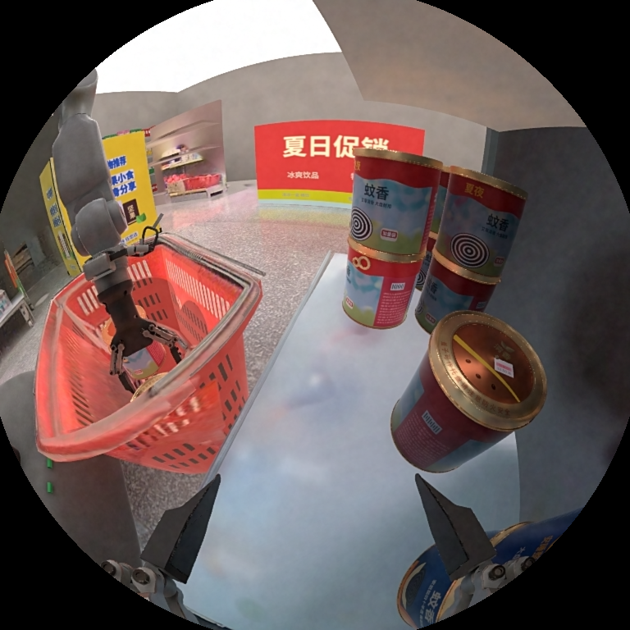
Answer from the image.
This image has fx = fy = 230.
Prompt: Along the viewing direction, how far away is the point at (417, 454)?
a: 14.1 centimetres
b: 27.7 centimetres
c: 19.7 centimetres
d: 38.9 centimetres
Response: c

Prompt: Is the distance from the camera to the point at (472, 289) smaller than the distance from the camera to the point at (216, 329)?
a: No
b: Yes
Response: a

Prompt: quick q: the point at (95, 343) under 20 centimetres from the cam?
a: No
b: Yes
Response: a

Prompt: What's the depth of the point at (224, 430) in this frame?
a: 6.9 centimetres
b: 18.9 centimetres
c: 11.5 centimetres
d: 31.3 centimetres
Response: d

Prompt: Compute the depth of the point at (163, 446) in camera coordinates.
a: 11.9 centimetres
b: 6.6 centimetres
c: 21.6 centimetres
Response: c

Prompt: Give the depth of the point at (120, 474) relative to the camera.
a: 85.6 centimetres
b: 45.6 centimetres
c: 160.8 centimetres
d: 24.3 centimetres
Response: d

Prompt: How far is the point at (163, 446) from the point at (224, 430)?
a: 11.1 centimetres
b: 23.5 centimetres
c: 50.1 centimetres
Response: a

